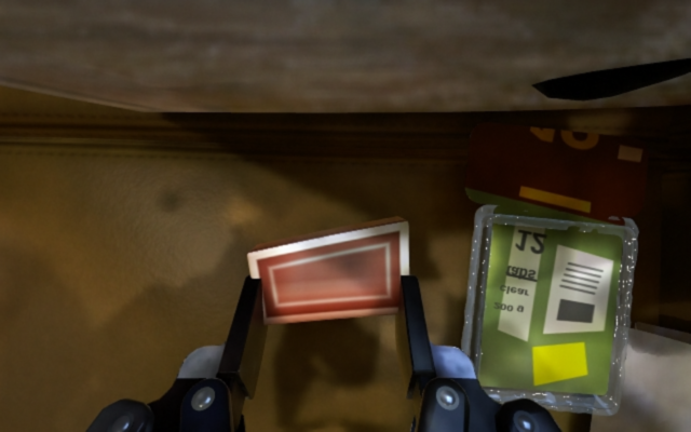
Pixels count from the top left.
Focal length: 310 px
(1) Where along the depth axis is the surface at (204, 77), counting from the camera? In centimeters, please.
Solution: 7.2 centimeters
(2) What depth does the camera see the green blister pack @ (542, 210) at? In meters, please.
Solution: 0.158 meters
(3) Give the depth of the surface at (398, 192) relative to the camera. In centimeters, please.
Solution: 18.1 centimeters
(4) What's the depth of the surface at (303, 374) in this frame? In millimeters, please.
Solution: 164 millimeters
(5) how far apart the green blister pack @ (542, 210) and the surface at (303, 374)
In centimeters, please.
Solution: 15.2 centimeters
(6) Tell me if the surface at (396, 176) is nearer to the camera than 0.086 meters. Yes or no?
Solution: no
